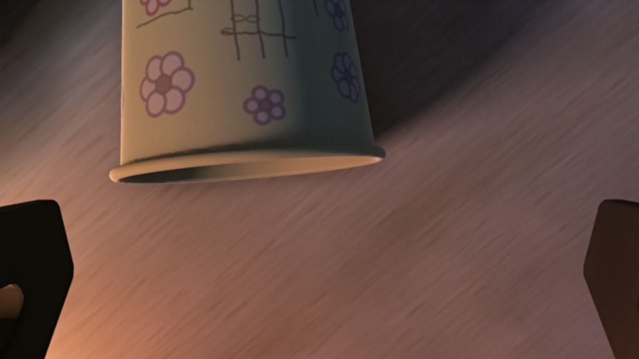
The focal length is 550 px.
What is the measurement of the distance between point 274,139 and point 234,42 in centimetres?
2.3

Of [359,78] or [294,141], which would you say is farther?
[359,78]

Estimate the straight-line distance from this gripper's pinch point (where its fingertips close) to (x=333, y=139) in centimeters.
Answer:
4.0

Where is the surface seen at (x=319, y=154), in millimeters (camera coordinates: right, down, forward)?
(0, -5, 118)

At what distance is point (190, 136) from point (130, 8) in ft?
0.128

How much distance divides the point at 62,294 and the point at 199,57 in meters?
0.057

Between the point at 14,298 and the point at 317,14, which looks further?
the point at 317,14

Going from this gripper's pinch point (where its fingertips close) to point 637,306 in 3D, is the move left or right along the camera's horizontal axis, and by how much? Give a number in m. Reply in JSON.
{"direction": "right", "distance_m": 0.042}

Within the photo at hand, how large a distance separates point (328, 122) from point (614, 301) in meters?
0.067

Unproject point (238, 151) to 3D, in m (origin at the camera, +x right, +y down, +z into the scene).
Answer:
(-0.017, -0.006, 0.113)

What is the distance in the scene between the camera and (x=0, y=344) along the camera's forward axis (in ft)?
0.236

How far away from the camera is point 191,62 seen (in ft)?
0.390

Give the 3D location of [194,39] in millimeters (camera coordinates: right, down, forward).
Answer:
(-27, -31, 119)

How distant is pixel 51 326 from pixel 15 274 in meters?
0.014

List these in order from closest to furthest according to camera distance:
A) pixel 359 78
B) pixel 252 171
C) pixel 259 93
pixel 259 93
pixel 359 78
pixel 252 171

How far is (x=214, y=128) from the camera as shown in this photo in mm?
116

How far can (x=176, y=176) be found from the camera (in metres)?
0.170

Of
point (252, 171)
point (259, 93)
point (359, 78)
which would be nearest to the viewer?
point (259, 93)

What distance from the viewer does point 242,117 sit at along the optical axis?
0.382 ft

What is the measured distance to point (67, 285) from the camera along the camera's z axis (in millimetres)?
88

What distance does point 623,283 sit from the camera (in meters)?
0.079

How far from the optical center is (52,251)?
83mm

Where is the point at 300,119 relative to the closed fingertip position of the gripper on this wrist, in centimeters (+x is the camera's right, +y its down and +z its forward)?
(-0.6, -2.2, 3.1)

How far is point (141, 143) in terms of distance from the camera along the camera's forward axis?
0.406ft

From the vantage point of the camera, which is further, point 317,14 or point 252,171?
point 252,171
